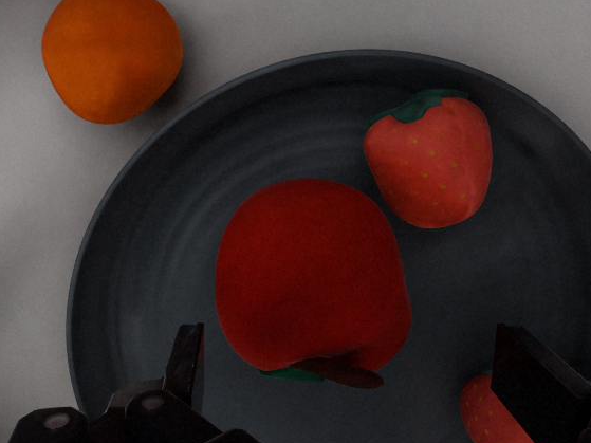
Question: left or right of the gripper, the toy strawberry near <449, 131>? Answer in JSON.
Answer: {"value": "right"}

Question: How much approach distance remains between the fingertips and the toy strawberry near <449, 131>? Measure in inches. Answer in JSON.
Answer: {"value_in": 1.5}

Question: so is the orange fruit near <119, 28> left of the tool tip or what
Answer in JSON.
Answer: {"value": true}

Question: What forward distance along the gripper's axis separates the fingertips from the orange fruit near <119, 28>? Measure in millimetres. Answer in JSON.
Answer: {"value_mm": 48}

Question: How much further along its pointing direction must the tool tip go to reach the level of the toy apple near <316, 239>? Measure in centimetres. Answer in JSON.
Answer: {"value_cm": 1.4}

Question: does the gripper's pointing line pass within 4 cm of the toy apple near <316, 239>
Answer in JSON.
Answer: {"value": true}

